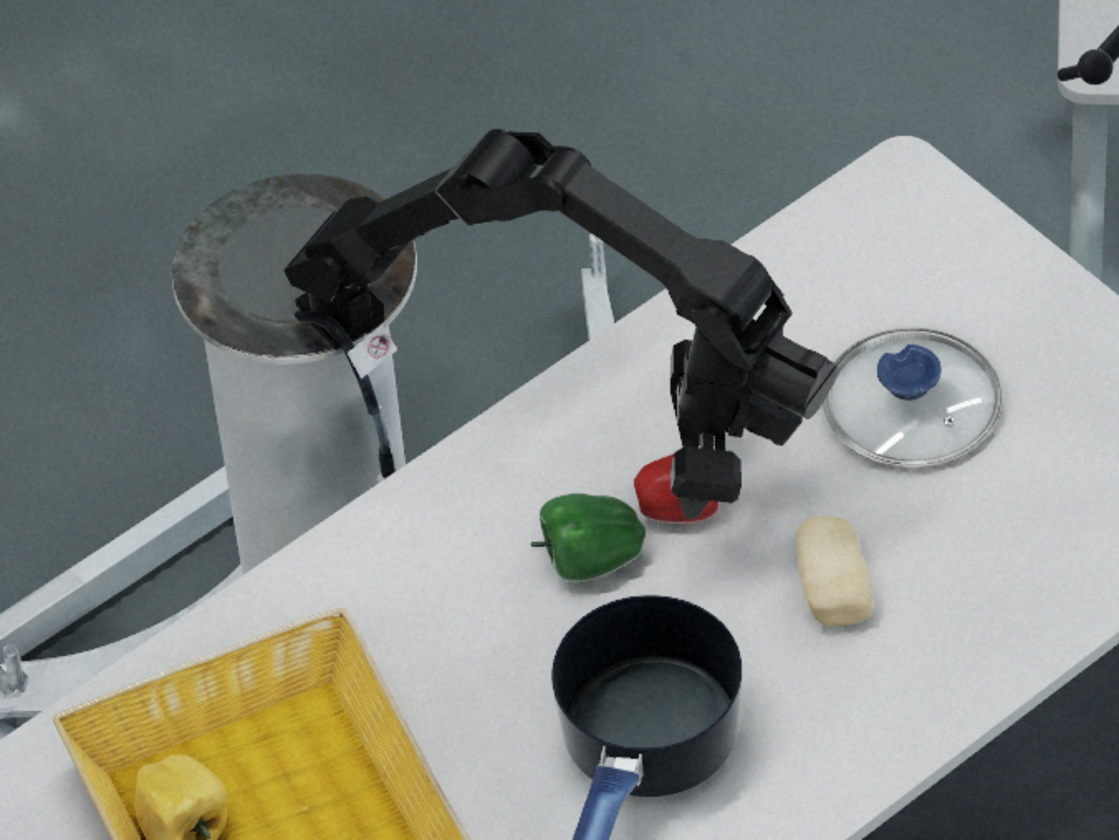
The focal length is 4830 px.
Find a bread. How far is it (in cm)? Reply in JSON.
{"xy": [828, 587], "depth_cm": 439.6}
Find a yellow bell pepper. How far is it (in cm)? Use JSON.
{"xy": [179, 812], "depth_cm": 423.1}
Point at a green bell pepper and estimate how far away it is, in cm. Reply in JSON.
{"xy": [619, 535], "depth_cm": 443.6}
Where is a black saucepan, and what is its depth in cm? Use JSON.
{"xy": [681, 713], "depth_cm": 435.4}
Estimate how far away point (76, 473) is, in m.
5.538
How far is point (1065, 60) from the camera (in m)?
5.308
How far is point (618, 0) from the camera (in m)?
6.003
